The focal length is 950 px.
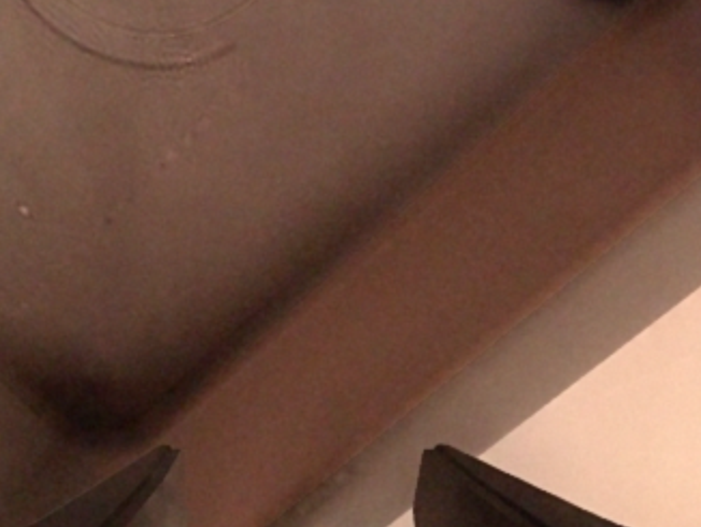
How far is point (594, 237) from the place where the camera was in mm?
123

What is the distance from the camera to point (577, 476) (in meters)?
0.134

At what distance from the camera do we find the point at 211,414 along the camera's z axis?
186 millimetres

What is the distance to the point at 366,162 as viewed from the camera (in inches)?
7.37

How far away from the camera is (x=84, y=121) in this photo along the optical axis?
0.609 ft

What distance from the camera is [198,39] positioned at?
0.181 m

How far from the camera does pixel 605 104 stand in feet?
0.511

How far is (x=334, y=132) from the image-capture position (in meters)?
0.186

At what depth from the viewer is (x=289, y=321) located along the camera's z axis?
192mm
